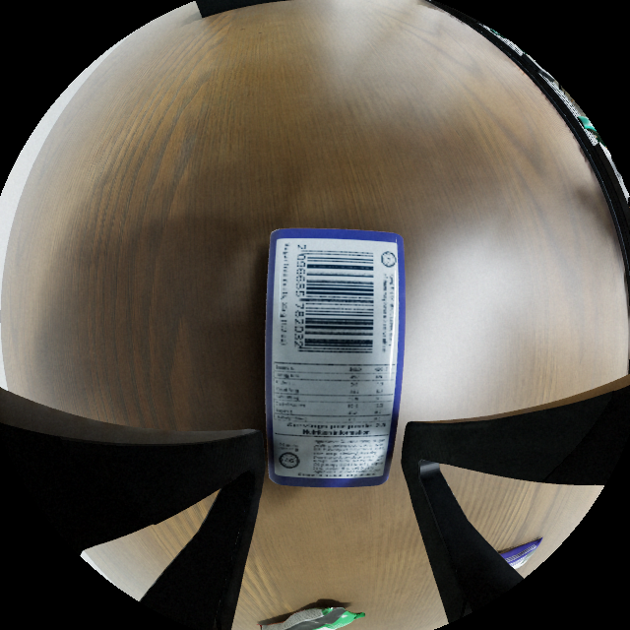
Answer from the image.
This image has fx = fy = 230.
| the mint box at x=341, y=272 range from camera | 2.3 inches. |
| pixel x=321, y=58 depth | 3.4 inches. |
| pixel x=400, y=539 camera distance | 3.0 inches. |
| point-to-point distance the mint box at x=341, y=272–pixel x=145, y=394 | 3.9 inches. |
